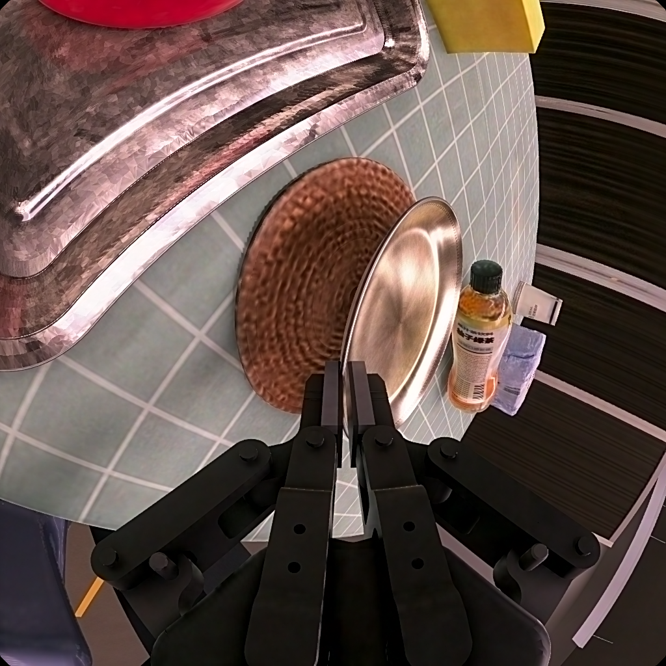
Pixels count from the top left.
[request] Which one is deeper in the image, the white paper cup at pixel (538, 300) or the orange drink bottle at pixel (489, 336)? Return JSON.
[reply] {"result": "white paper cup"}
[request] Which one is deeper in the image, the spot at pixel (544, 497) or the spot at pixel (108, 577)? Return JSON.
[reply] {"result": "spot at pixel (544, 497)"}
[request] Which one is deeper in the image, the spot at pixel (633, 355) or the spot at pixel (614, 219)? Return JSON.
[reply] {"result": "spot at pixel (633, 355)"}
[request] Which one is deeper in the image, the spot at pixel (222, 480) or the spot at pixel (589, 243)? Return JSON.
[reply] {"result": "spot at pixel (589, 243)"}
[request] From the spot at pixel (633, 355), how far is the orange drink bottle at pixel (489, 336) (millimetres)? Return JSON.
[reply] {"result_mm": 873}
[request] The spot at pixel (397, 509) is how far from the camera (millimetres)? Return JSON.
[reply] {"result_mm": 62}
